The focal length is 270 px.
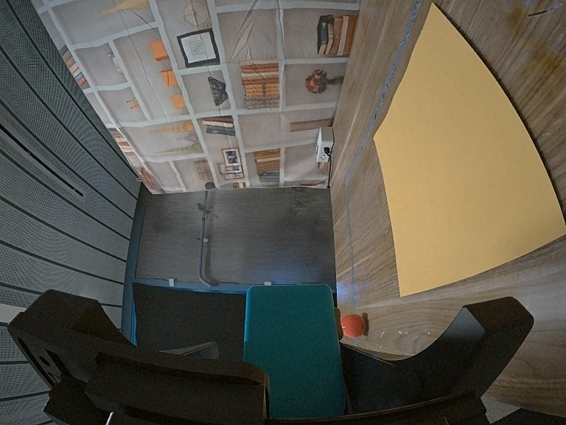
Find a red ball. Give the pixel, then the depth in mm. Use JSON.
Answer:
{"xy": [356, 324], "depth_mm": 531}

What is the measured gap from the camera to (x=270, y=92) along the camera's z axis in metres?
0.750

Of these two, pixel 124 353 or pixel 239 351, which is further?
pixel 239 351

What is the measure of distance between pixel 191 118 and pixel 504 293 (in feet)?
3.008

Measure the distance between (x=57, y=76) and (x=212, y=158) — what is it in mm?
1253

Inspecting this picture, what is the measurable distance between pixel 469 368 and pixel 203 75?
0.808 meters

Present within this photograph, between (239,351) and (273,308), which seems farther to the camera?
(239,351)

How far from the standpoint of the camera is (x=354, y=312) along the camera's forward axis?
646mm

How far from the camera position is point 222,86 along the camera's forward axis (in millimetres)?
717

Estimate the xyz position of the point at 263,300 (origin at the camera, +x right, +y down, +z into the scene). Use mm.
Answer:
(-11, 51, 149)

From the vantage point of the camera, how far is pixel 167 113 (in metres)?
0.794

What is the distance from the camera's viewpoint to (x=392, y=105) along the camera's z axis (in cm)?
39.8

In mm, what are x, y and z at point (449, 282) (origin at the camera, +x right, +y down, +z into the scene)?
(187, 79, 253)

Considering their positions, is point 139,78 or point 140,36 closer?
point 140,36

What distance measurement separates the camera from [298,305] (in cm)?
14.7

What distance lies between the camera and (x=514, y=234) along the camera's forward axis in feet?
0.524

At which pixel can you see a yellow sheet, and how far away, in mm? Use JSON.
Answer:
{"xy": [469, 222], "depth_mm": 224}

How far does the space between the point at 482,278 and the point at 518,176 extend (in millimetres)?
103

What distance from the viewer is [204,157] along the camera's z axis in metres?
1.039

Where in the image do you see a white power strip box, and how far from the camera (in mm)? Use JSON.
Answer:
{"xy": [324, 153], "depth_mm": 965}
